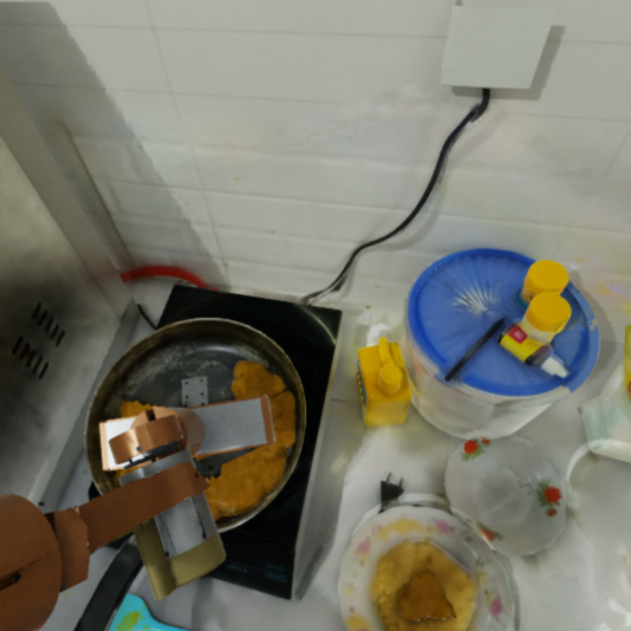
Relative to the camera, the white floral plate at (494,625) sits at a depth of 26.6 inches.
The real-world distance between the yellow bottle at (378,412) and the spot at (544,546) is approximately 10.0 inches.
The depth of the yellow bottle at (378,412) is 30.7 inches.
